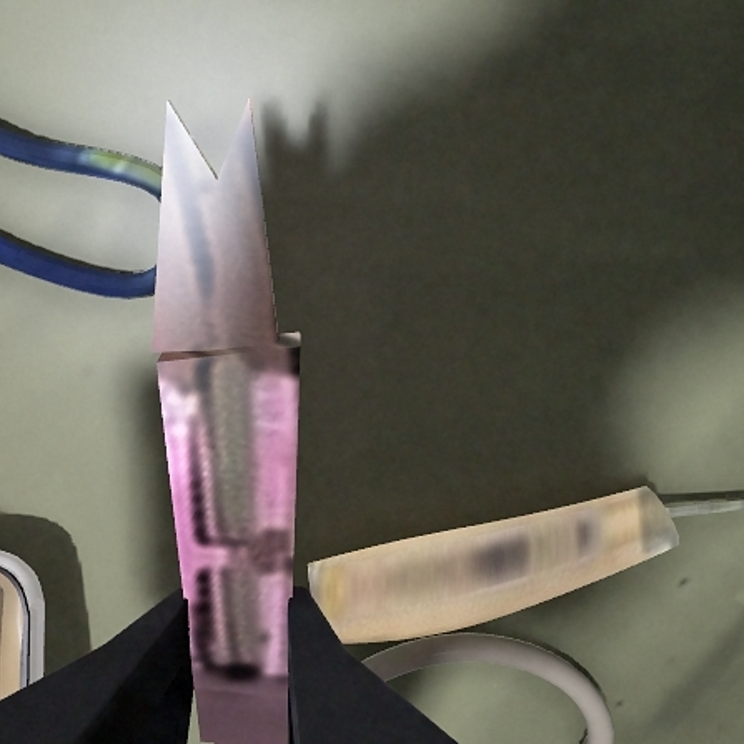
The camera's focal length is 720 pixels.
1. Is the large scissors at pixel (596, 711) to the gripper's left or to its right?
From what I can see, right.
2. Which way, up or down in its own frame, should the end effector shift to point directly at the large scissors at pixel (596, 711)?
To aim directly at the large scissors at pixel (596, 711), the end effector must shift, in its own frame, down.
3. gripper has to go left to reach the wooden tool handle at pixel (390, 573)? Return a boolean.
false
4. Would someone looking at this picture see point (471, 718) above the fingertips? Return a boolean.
False.
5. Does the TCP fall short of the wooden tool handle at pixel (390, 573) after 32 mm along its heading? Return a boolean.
true
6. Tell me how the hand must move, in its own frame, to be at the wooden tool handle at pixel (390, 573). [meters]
Move 0.033 m right, 0.020 m down and 0.042 m forward.
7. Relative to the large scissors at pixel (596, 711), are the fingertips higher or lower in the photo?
The fingertips are higher in the photo.
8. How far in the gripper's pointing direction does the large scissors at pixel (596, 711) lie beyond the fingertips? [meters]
Around 0.053 m forward.
